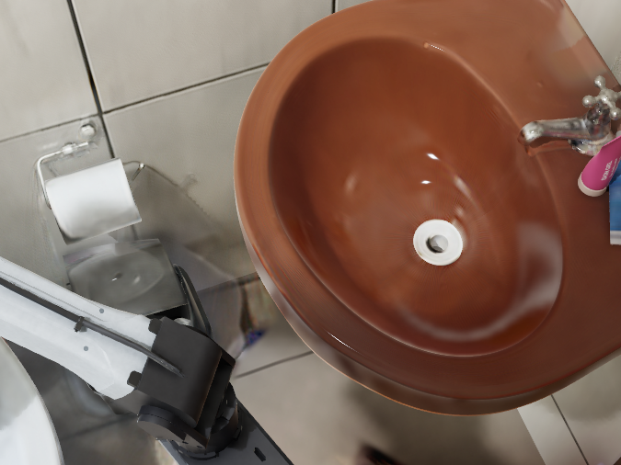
Tell me the depth offset from the pink tube at (606, 166) to the spot at pixel (350, 131). Measure in cm.
Measured from the camera, the spot at pixel (350, 131) sits behind the pink tube at (606, 166) by 19 cm.

What is the depth value of the white toilet paper roll at (99, 195) in cm?
Judging by eye, the white toilet paper roll at (99, 195) is 142 cm from the camera.

Determine the distance from the white toilet paper roll at (99, 195) to the silver tap spout at (584, 132). Measure in cm.
The segment joining the white toilet paper roll at (99, 195) and the silver tap spout at (584, 132) has a length of 63 cm.

How far away does the silver tap spout at (584, 132) sit from the point where this was shot in cm?
The silver tap spout at (584, 132) appears at a camera distance of 114 cm.

Could you estimate how far the silver tap handle at (608, 95) is from the camera in cm?
Relative to the camera, the silver tap handle at (608, 95) sits at a depth of 111 cm.

